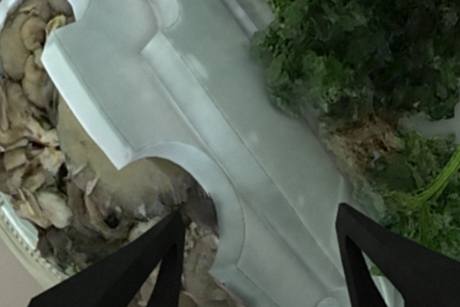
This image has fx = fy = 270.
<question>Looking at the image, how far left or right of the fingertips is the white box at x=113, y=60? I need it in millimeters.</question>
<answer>The horizontal offset in the image from the tool tip to the white box is 91 mm to the left.</answer>
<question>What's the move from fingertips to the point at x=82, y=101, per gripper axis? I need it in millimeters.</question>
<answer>To bring the fingertips to the point at x=82, y=101, the gripper must move 102 mm to the left, 43 mm up and 47 mm forward.</answer>
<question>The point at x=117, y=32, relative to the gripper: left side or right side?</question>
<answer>In this image, the point at x=117, y=32 sits on the gripper's left.</answer>
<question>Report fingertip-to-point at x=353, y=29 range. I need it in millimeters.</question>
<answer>The point at x=353, y=29 sits 153 mm from the gripper's fingertips.</answer>
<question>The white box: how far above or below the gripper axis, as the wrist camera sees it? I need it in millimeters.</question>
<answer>On the wrist cam picture, the white box is away from where the fingers aim, vertically, by 61 mm up.</answer>
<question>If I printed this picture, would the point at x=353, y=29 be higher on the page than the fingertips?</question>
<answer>Yes.</answer>
